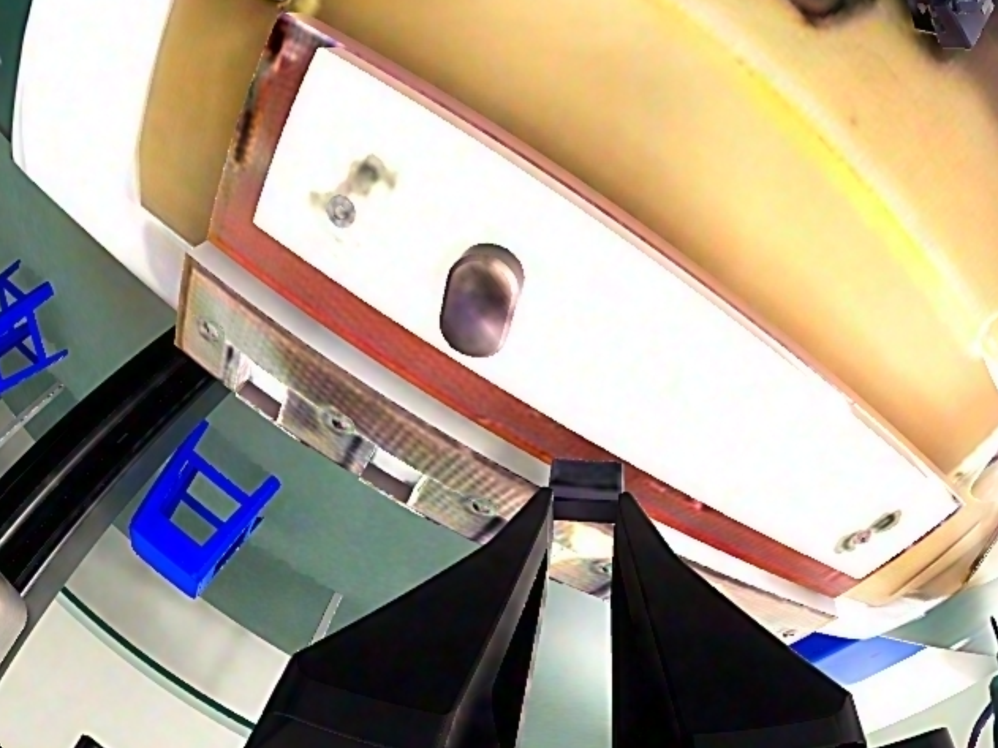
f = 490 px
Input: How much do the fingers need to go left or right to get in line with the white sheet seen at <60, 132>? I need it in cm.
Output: Left: 20.5 centimetres
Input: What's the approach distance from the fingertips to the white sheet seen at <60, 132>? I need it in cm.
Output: ~2.3 centimetres
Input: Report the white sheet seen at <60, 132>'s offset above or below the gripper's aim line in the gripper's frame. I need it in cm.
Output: Up: 11.1 centimetres
